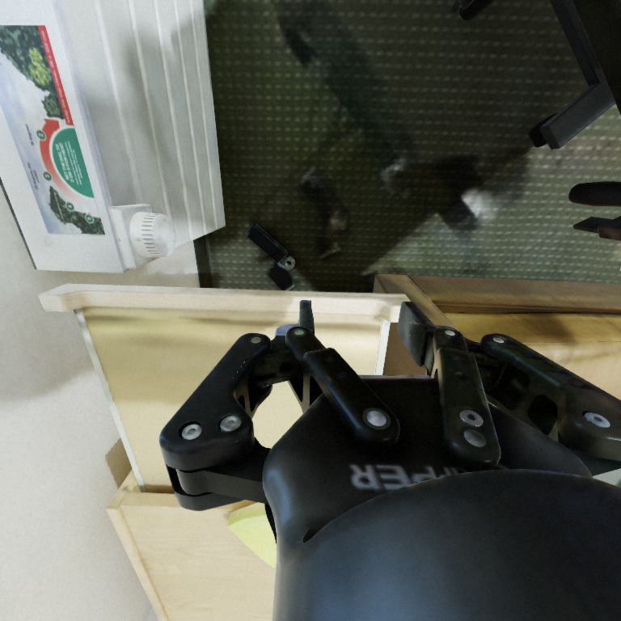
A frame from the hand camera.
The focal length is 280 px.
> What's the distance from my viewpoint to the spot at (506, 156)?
814 millimeters.
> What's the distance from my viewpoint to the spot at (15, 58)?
283 millimeters.
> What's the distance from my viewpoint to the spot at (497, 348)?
113 millimeters.
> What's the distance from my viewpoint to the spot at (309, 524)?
55 millimeters.
